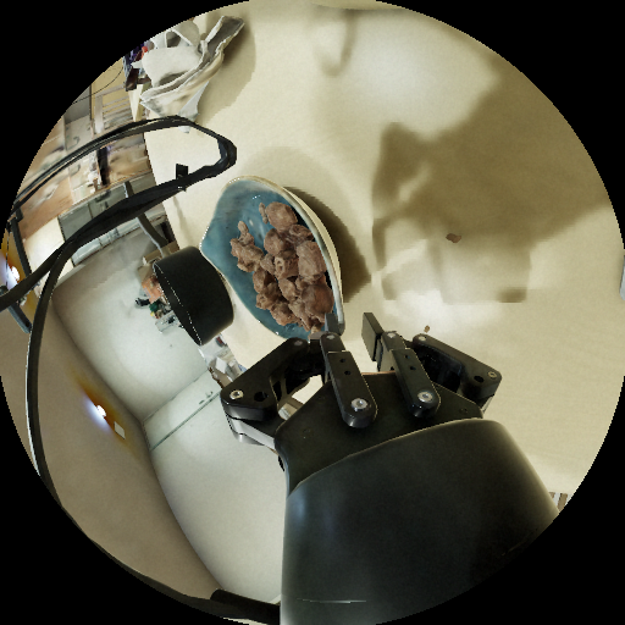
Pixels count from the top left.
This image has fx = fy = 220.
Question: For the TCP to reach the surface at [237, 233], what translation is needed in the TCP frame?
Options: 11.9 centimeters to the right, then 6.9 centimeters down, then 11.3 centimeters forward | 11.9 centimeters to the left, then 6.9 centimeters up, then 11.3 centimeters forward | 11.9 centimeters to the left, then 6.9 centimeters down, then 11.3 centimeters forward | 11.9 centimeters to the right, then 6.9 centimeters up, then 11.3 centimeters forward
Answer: 11.9 centimeters to the left, then 6.9 centimeters up, then 11.3 centimeters forward

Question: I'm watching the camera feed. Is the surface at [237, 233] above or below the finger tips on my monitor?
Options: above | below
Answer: above

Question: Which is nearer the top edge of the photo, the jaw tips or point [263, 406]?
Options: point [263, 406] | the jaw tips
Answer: the jaw tips

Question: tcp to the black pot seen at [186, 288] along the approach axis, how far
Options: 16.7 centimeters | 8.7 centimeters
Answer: 16.7 centimeters

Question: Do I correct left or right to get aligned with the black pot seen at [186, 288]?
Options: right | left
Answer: left

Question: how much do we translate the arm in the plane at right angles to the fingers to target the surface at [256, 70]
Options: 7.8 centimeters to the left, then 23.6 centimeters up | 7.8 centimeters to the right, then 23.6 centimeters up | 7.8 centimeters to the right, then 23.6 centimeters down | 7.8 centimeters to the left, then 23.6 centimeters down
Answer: 7.8 centimeters to the left, then 23.6 centimeters up

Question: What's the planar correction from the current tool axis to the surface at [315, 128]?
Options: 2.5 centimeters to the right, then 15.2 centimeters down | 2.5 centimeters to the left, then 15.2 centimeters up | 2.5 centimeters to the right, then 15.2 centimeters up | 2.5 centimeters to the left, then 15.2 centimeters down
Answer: 2.5 centimeters to the left, then 15.2 centimeters up

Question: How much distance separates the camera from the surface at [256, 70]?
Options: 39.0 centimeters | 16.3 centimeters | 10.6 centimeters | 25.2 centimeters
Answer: 10.6 centimeters

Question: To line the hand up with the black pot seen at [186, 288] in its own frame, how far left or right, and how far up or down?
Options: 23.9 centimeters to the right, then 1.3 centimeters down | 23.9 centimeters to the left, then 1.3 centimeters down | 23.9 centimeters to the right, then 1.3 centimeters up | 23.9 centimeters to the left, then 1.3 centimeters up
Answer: 23.9 centimeters to the left, then 1.3 centimeters down

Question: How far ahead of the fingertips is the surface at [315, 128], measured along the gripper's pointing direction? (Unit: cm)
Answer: 1.3 centimeters

